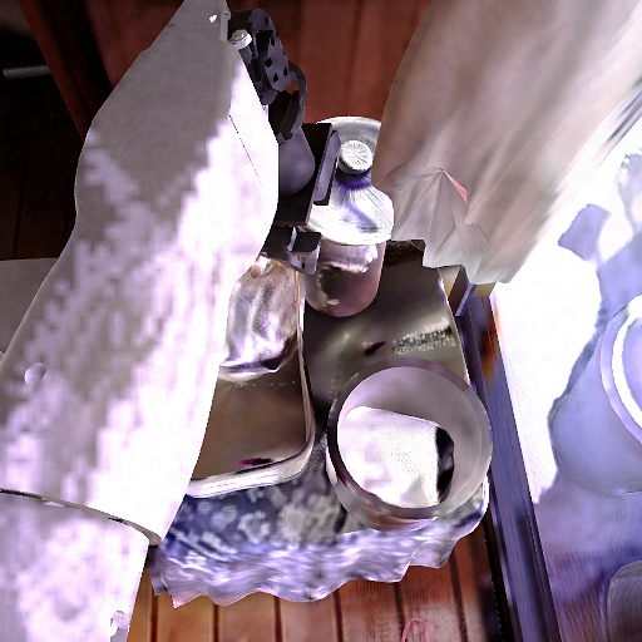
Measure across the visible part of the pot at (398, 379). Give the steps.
True span ≈ 20.5 cm
Edge pixels: (396, 357), (423, 526)
Span in pixels = √((423 − 396)² + (526 − 357)²) = 171 px
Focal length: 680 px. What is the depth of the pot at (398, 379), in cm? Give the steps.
Depth = focal length × true span ÷ span in pixels = 680 × 20.5 ÷ 171 = 81.5 cm
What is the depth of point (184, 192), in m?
0.35
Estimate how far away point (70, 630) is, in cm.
25.6
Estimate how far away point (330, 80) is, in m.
0.85
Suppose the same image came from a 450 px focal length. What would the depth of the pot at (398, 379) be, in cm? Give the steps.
Depth = focal length × true span ÷ span in pixels = 450 × 20.5 ÷ 171 = 53.9 cm
